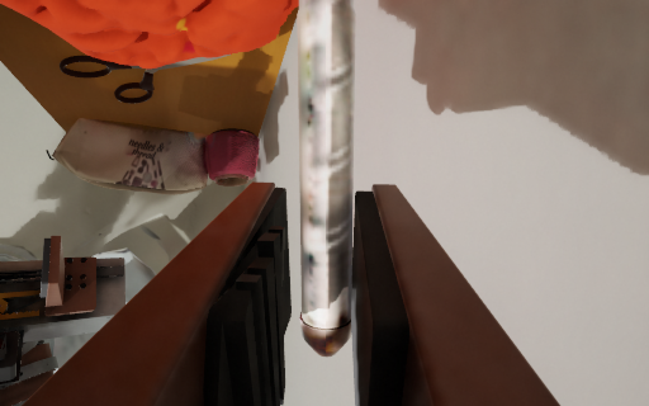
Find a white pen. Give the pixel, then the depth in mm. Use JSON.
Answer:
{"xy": [330, 277], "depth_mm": 63}

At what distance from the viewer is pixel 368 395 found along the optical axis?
0.032m

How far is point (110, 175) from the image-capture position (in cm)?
53.3

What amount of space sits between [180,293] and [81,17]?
0.322 m

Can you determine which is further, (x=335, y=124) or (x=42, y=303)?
(x=42, y=303)

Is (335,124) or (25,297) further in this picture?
(25,297)

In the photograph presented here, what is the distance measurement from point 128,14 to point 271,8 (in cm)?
10.5

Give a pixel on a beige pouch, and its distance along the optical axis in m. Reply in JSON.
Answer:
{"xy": [154, 161], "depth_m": 0.560}

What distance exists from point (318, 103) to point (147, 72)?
44.6 centimetres

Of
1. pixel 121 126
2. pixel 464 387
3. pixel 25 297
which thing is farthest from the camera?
pixel 121 126

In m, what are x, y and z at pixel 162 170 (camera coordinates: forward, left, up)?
(0.566, 0.257, 0.051)

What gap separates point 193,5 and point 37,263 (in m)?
0.213

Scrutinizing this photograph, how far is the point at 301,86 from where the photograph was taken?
5.9cm

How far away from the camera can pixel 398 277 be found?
0.035m

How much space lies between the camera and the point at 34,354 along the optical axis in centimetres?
37.4

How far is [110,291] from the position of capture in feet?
0.875

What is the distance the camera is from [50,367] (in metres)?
0.380

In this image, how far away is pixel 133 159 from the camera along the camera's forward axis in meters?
0.545

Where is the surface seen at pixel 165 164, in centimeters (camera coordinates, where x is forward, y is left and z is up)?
(57.0, 25.4, 6.2)

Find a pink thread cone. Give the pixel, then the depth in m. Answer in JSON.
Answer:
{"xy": [241, 164], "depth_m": 0.591}
